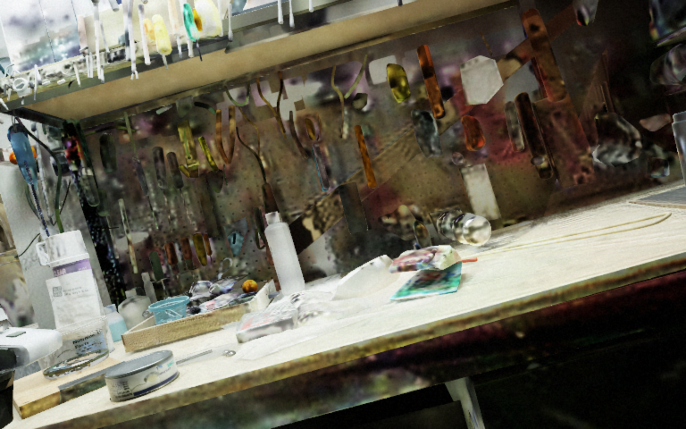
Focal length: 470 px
the spot at x=73, y=113 camera depth: 111.1 cm
the spot at x=179, y=248 distance from the spot at x=366, y=6: 71.0 cm
range to the spot at x=280, y=136: 115.8 cm
nearer of the spot at x=648, y=365 and the spot at x=179, y=248: the spot at x=648, y=365
depth to the spot at x=207, y=327: 87.2 cm
distance camera to the spot at x=366, y=6: 89.6 cm
